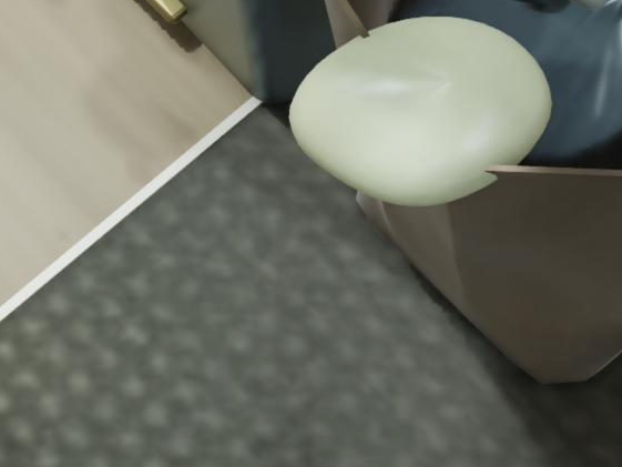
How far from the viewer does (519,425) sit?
89.0cm

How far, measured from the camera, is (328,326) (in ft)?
3.017

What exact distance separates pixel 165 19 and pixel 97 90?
3.08 inches

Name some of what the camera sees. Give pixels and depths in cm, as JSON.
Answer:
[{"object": "pale green oval disc", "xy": [399, 101], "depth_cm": 54.2}]

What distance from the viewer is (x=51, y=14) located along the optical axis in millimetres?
1018

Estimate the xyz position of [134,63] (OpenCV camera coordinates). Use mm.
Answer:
(-134, -130, 999)

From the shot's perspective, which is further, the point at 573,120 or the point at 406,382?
the point at 406,382

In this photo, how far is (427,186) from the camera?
54.3 cm

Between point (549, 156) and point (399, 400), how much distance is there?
0.252 metres

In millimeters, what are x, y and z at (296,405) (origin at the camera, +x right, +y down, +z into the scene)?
(-10, 117, 901)

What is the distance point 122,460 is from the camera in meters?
0.892

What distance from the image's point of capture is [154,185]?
96.0 cm

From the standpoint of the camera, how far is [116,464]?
35.07 inches

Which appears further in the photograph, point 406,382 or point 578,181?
point 406,382

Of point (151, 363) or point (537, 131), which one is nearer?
point (537, 131)

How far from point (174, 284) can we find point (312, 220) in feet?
0.357

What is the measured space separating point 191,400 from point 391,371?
0.457ft

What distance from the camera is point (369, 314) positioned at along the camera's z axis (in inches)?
36.28
